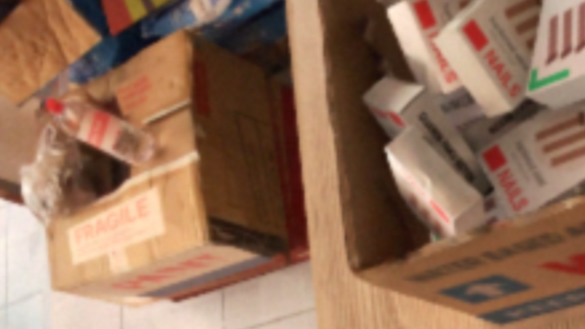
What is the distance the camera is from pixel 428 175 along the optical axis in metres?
0.624

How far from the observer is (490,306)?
2.371ft

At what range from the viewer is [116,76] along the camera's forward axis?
196.1 cm

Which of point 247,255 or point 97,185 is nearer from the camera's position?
point 247,255

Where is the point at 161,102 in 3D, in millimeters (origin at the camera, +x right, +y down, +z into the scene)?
(-246, -115, 1854)

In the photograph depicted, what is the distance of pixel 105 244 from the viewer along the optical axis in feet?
6.078

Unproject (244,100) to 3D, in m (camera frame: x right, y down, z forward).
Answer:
(-0.095, -0.125, 1.945)

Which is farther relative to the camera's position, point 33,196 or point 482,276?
point 33,196

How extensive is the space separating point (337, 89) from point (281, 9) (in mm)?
1351

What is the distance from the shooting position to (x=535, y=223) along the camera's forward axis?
0.563 meters

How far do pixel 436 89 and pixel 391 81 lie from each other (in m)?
0.043

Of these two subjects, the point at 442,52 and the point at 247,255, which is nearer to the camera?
the point at 442,52

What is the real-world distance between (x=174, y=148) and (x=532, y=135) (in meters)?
1.188

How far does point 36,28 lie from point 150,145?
1.189ft

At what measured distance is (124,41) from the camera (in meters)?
1.905

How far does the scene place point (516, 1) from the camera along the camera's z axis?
26.44 inches

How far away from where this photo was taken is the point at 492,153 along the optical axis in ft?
2.228
